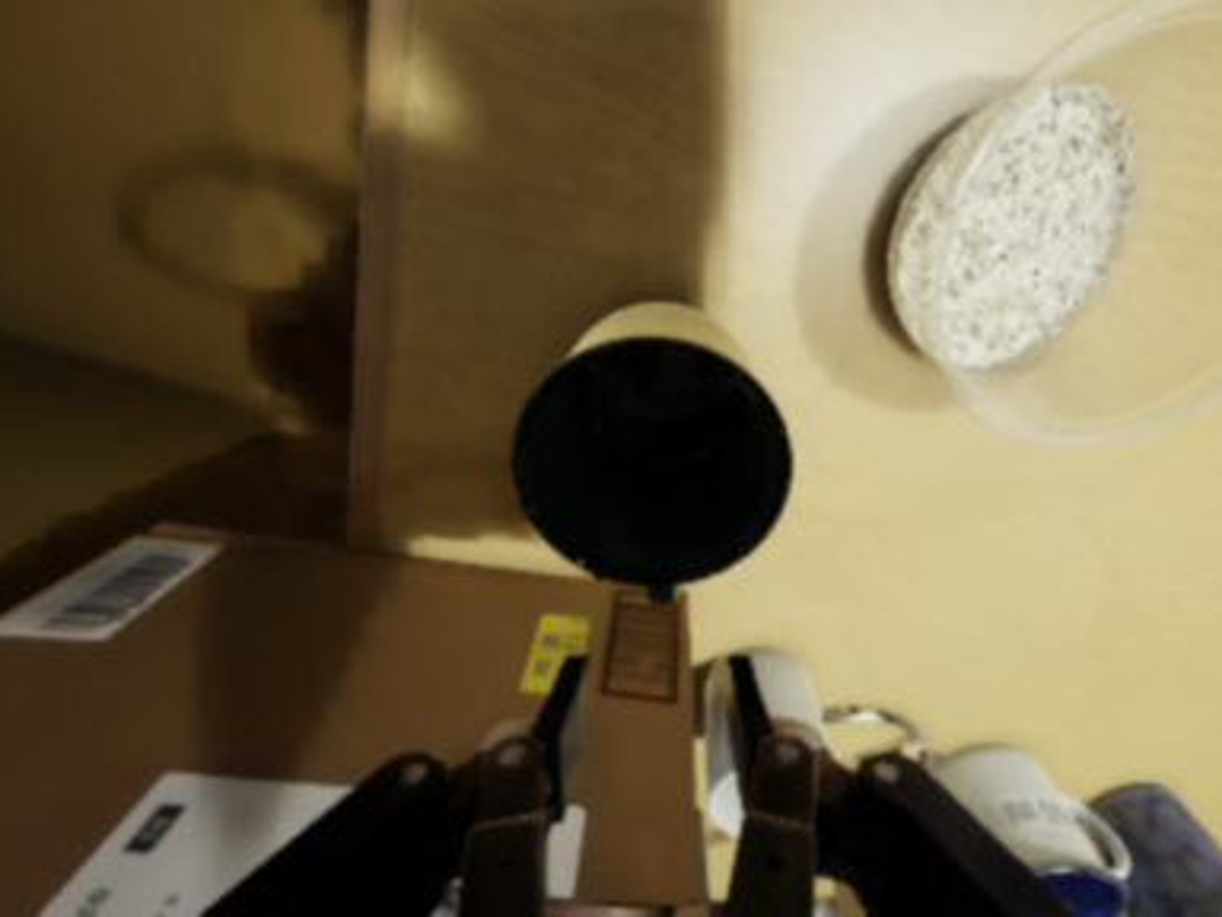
Prompt: How broad is the dark mug at column 679, row 498?
Response: approximately 10.4 centimeters

Prompt: The dark mug at column 679, row 498 is how far from the camera?
Response: approximately 25.1 centimeters

